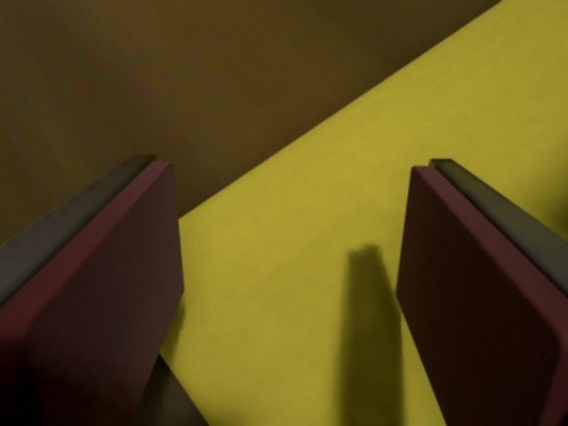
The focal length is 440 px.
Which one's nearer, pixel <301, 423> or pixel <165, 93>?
Pixel <301, 423>
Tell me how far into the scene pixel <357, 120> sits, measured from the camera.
115 mm
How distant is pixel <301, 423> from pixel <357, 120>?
72 mm
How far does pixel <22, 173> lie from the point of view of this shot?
114 mm
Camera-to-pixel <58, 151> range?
117 mm
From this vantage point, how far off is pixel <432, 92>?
119 mm
